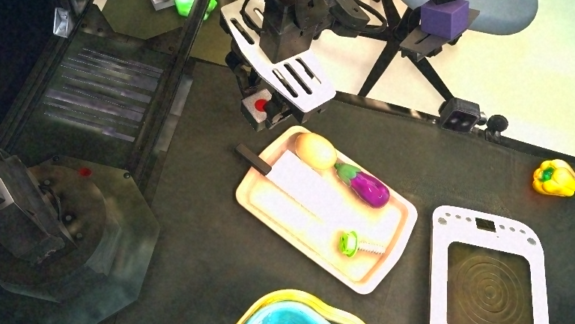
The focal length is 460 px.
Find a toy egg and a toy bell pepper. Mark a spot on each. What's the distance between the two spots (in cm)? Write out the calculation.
Toy egg: pixel (317, 157), depth ≈ 61.4 cm
Toy bell pepper: pixel (555, 186), depth ≈ 65.5 cm
Offset across the image ≈ 34.3 cm
Depth offset = 65.5 − 61.4 = 4.1 cm
Distance = √(offset across the image² + depth offset²) = √(34.3² + 4.1²) = 34.5 cm
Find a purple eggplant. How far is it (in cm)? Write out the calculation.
Pixel: (369, 196)
Edge pixels: (339, 164), (387, 203)
Apparent size = √((387 − 339)² + (203 − 164)²) = 62 px
True size ≈ 8.2 cm
Depth = focal length × true size / apparent size = 460 × 8.2 / 62 = 60.8 cm
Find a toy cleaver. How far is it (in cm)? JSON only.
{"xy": [295, 172], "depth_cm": 63.0}
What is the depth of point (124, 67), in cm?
67.6
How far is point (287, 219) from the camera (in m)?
0.612
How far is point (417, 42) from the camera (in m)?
0.690
